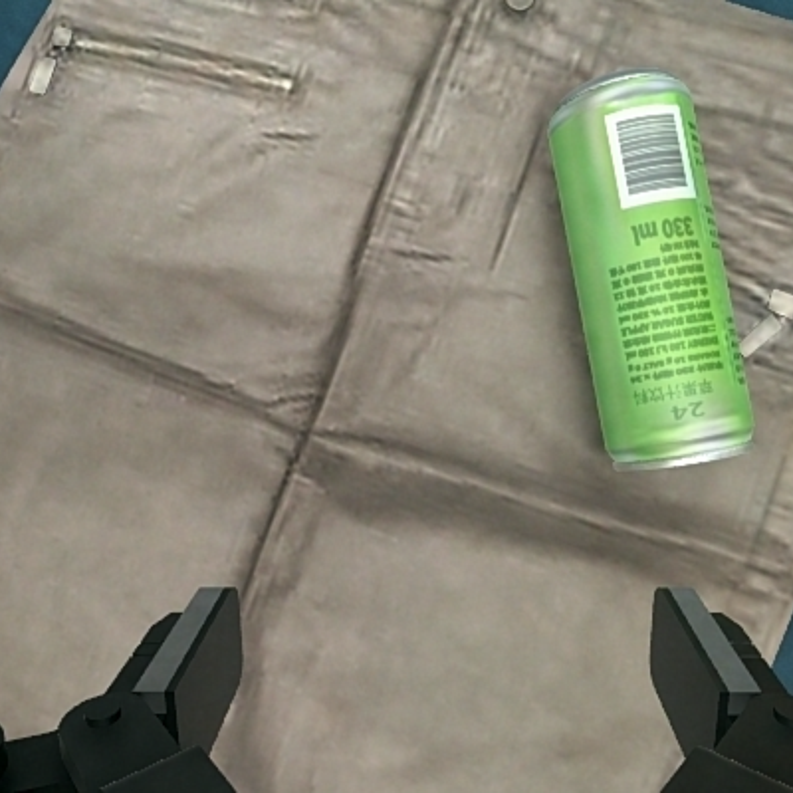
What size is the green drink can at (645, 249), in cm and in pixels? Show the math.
Physical size ≈ 14.7 cm
Opposite edges: (612, 71), (685, 465)
Size in the image = √((685 - 612)² + (465 - 71)²) = 401 px
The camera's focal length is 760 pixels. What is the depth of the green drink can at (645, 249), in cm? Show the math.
Depth = focal length · physical size / size in the image = 760 · 14.7 / 401 = 27.9 cm
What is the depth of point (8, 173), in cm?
34.2
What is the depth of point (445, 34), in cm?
33.7
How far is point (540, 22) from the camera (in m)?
0.337
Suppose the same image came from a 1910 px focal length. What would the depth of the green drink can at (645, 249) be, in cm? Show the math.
Depth = focal length · physical size / size in the image = 1910 · 14.7 / 401 = 70.0 cm
